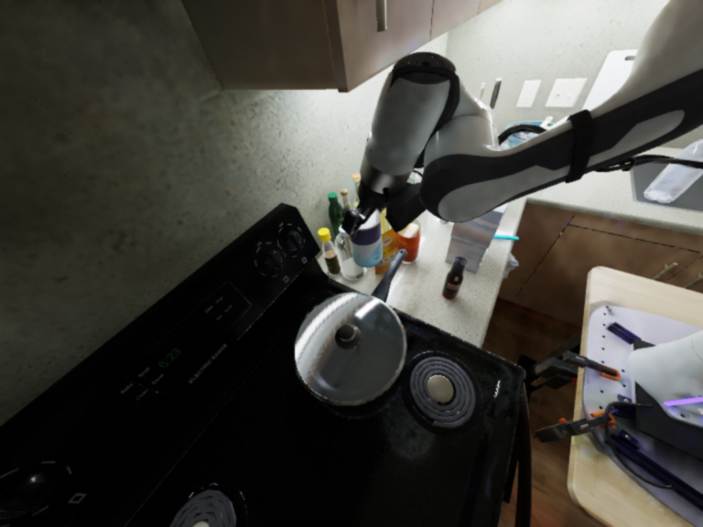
As the crow flies, the small dark sauce bottle at x=451, y=280 to the spot at x=284, y=186 is 549 mm.
Along the camera's viewing axis, the small dark sauce bottle at x=451, y=280 is 659 mm out.
The spot at x=556, y=66 lies at roughly 1106 mm from the camera.
The glass pan lid at x=344, y=371 lies at roughly 500 mm from the camera.
Of the spot at x=81, y=278 and the black cord at x=607, y=433, the camera is farther from the black cord at x=607, y=433.
Relative to the camera, the spot at x=21, y=341 sits at a depth of 350 mm.
